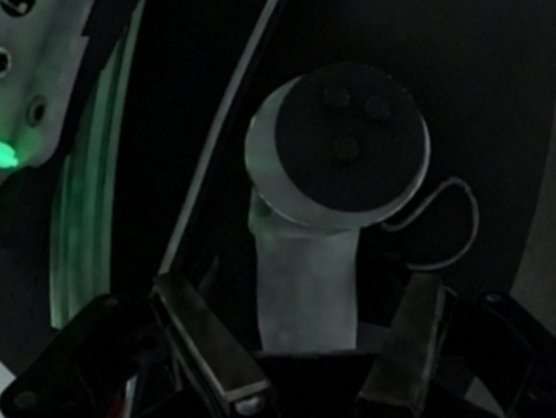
Q1. I need to know if the hand controller at (x=317, y=172) is closer than 9 centimeters to the camera.
A1. no

Q2. Distance of the surface at (x=158, y=271) from the lens in cm? Digits only.
A2. 17.8

Q3. Say which is nearer to the lens: the surface at (x=355, y=56) or the surface at (x=494, y=387).
A3. surface at (x=494, y=387)

